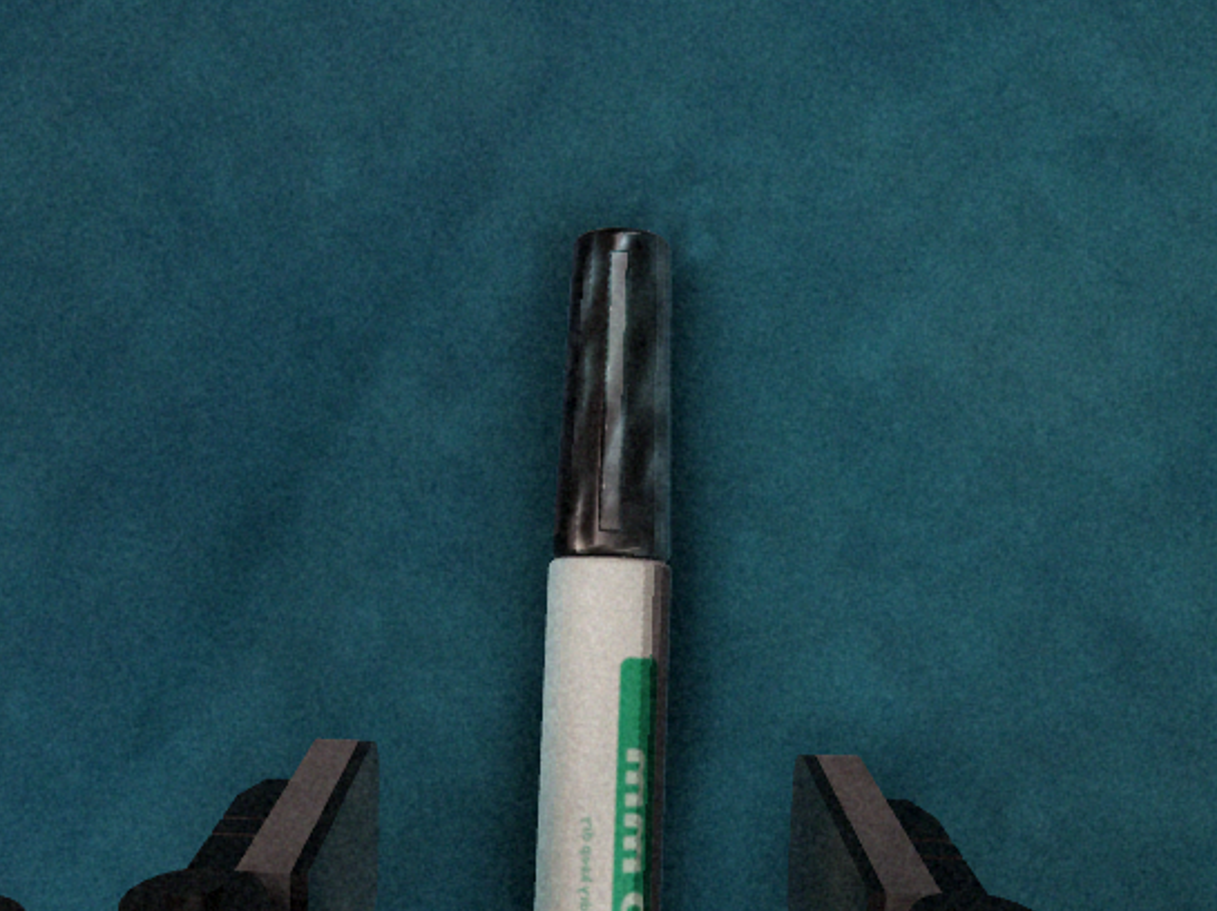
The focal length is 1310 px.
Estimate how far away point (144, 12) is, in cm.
19.7
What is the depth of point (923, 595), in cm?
18.1
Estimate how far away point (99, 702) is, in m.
0.181
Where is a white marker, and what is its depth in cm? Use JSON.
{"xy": [588, 731], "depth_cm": 16.3}
